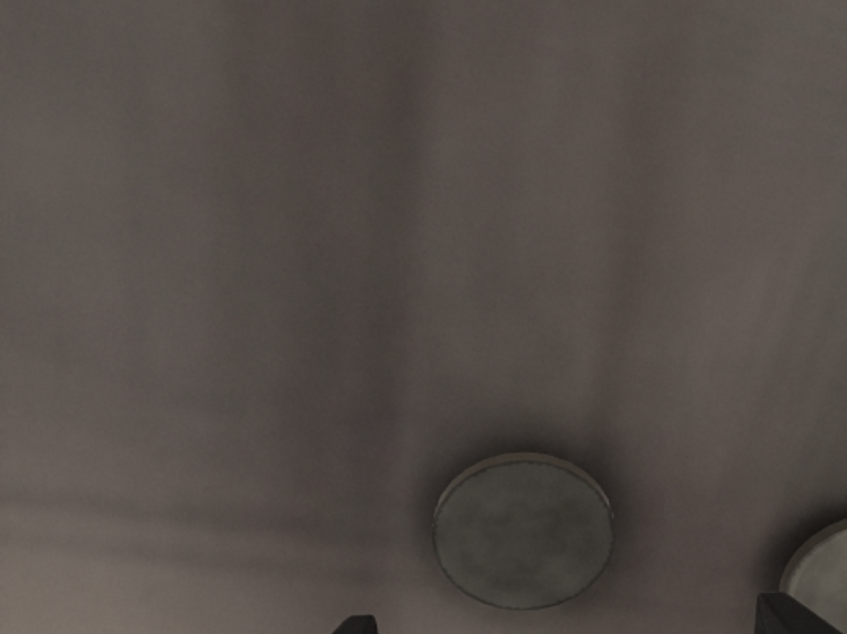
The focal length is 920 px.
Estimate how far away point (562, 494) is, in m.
0.123
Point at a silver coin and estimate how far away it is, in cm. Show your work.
Location: (560, 533)
Edges: (432, 531), (614, 531)
Size in pixels = 614 - 432 = 182 px
Real size ≈ 2.5 cm
Depth = focal length * real size / size in pixels = 920 * 2.5 / 182 = 12.6 cm
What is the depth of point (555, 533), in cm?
12.6
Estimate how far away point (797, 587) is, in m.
0.130
